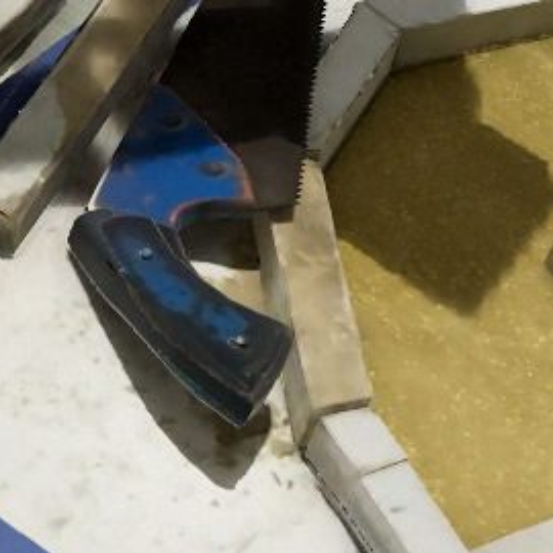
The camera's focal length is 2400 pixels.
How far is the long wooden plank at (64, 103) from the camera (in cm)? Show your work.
Real span: about 3.5 cm
Opposite edges: (39, 85), (100, 129)
Apparent span = sqrt((100 - 39)^2 + (129 - 85)^2) = 75 px
Distance = focal length * real span / apparent span = 2400 * 3.5 / 75 = 112.0 cm
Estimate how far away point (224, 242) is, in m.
1.053
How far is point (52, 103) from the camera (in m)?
1.037
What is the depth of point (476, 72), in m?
1.171
